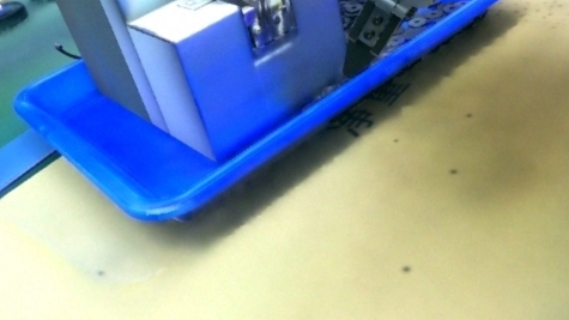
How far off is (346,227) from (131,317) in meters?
0.117

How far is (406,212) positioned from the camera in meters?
0.308

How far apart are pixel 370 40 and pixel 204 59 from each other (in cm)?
9.6

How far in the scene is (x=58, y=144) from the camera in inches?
15.07

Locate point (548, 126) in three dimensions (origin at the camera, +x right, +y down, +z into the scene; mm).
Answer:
(152, -19, 338)

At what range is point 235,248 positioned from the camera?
0.315 metres

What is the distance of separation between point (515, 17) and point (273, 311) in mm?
310

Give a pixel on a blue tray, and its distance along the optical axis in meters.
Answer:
(149, 174), 0.384 meters

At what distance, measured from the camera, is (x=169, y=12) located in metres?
0.362

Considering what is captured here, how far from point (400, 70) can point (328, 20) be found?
62 mm

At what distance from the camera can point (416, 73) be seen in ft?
1.367

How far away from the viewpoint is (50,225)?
0.368m

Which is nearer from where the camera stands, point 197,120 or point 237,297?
point 237,297

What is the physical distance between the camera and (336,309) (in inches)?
10.59

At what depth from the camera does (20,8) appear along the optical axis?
718 millimetres

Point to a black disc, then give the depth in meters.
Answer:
(10, 11), 0.721 meters

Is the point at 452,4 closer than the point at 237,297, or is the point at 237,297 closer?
the point at 237,297

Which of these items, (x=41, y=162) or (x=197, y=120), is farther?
(x=41, y=162)

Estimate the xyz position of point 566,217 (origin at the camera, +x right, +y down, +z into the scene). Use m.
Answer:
(0.135, 0.027, 0.282)
